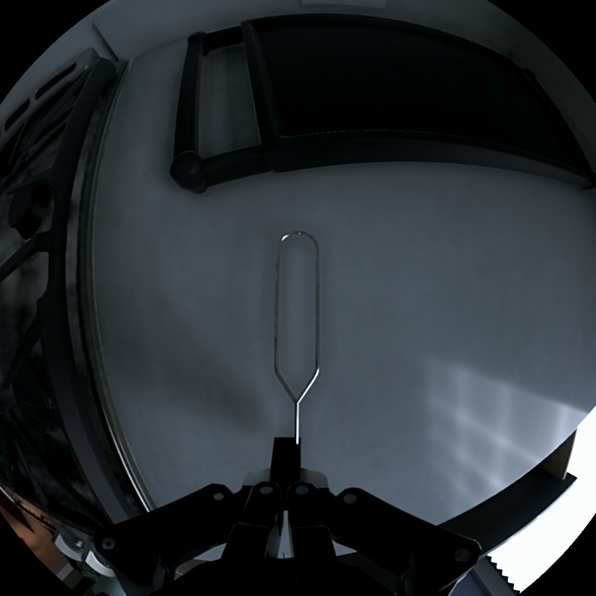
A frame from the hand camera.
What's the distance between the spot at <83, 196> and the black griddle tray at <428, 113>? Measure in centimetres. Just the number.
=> 29.2
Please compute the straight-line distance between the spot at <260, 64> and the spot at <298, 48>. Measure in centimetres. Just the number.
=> 5.0
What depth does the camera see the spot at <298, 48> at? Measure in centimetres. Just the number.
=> 14.3
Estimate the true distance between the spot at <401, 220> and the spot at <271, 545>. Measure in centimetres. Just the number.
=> 18.4
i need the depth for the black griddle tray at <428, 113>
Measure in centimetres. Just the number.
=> 13.6
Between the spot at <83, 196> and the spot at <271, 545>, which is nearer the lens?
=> spot at <271, 545>
